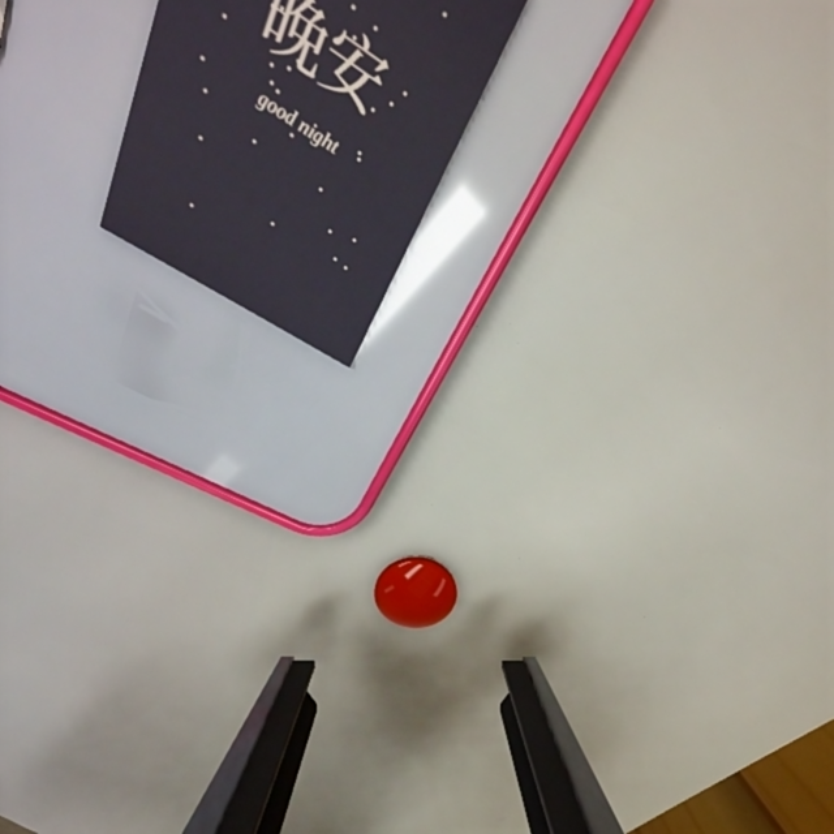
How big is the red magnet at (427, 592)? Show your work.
Real size: about 3.9 cm
Edges: (374, 592), (457, 592)
Size in the image = 457 - 374 = 83 px
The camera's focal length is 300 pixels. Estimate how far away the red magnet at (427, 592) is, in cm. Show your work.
Distance from the camera = focal length * real size / size in the image = 300 * 3.9 / 83 = 14.1 cm
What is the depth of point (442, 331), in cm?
10.8
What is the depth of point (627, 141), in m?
0.101
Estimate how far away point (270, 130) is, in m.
0.092
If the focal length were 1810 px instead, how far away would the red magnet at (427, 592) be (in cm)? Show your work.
Distance from the camera = focal length * real size / size in the image = 1810 * 3.9 / 83 = 85.0 cm
